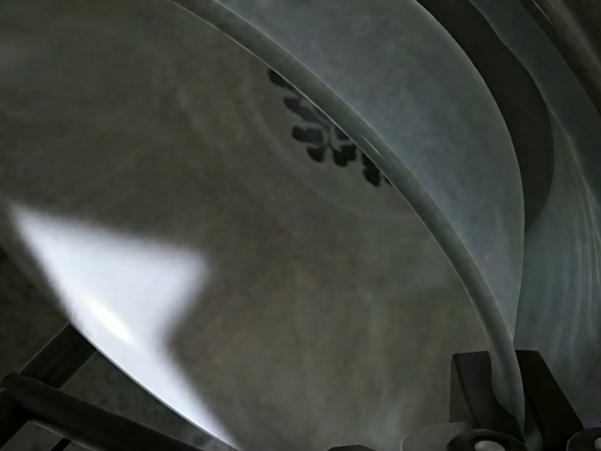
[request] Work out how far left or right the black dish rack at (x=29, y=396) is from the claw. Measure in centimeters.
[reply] 14.3 to the left
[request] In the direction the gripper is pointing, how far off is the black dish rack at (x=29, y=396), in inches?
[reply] 5.0
